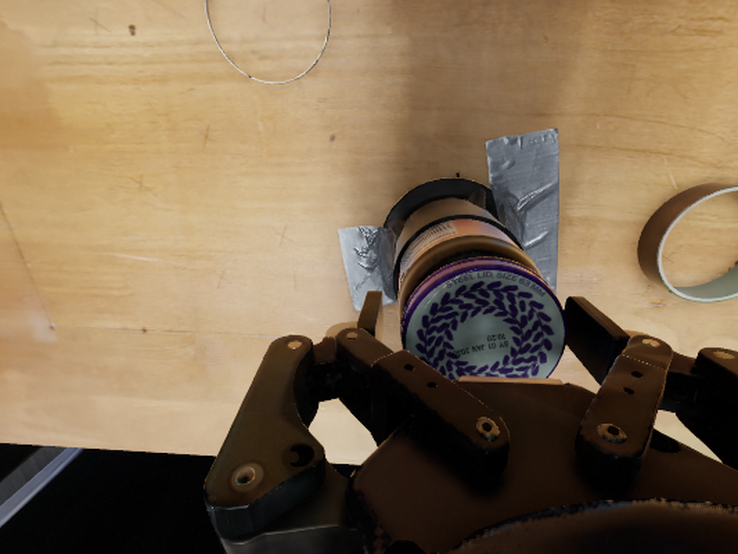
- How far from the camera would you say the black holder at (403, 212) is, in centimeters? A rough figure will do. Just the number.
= 25
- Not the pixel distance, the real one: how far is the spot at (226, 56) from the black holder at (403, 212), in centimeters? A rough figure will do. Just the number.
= 15
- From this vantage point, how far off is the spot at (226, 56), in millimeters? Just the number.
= 227
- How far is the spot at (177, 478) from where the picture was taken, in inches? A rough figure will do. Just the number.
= 25
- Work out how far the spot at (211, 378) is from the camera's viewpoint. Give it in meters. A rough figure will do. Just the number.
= 0.33
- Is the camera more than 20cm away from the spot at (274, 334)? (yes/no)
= yes
